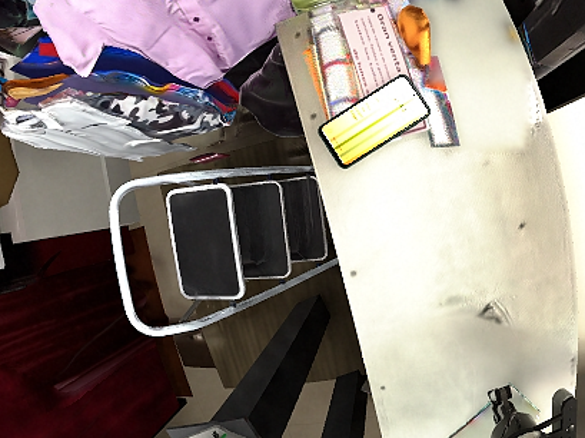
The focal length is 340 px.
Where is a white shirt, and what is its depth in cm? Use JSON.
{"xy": [62, 122], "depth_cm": 65.2}
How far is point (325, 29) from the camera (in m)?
0.531
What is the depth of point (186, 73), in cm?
80.4
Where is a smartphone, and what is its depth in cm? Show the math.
Position in the image: (388, 109)
Opposite edges: (360, 99), (388, 142)
Size in the image = √((388 - 360)² + (142 - 99)²) = 51 px
Actual size ≈ 8.0 cm
Distance = focal length · actual size / size in the image = 340 · 8.0 / 51 = 53.3 cm
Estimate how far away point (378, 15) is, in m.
0.509
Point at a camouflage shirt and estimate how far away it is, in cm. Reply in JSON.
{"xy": [163, 123], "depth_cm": 87.3}
